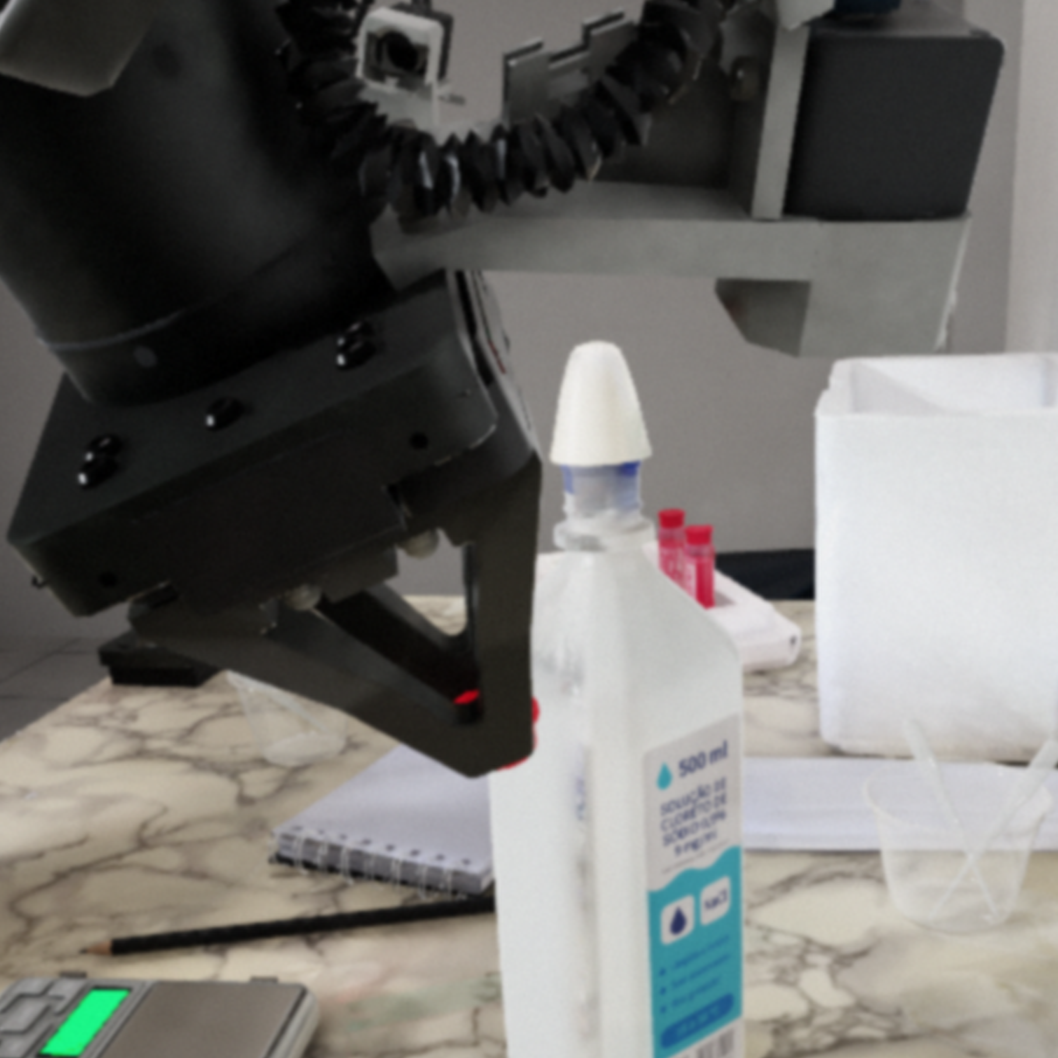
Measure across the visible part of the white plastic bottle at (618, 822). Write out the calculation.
Actual span ~ 7.0 cm
Edge pixels: (490, 824), (742, 822)
Span in the image = sqrt((742 - 490)**2 + (824 - 822)**2) = 252 px
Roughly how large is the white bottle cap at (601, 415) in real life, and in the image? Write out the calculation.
Actual span ~ 3.1 cm
Edge pixels: (601, 341), (601, 464)
Span in the image = 464 - 341 = 123 px
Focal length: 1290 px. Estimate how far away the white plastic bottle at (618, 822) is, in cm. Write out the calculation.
Distance = focal length * actual span / span in the image = 1290 * 7.0 / 252 = 35.8 cm
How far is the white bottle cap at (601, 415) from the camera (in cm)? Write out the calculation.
Distance = focal length * actual span / span in the image = 1290 * 3.1 / 123 = 32.5 cm
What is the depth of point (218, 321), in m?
0.172
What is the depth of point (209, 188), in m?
0.163
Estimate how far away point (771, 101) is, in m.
0.174
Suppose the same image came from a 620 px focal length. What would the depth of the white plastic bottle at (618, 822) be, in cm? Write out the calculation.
Distance = focal length * actual span / span in the image = 620 * 7.0 / 252 = 17.2 cm
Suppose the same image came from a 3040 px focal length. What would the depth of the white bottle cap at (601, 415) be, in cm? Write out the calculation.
Distance = focal length * actual span / span in the image = 3040 * 3.1 / 123 = 76.6 cm
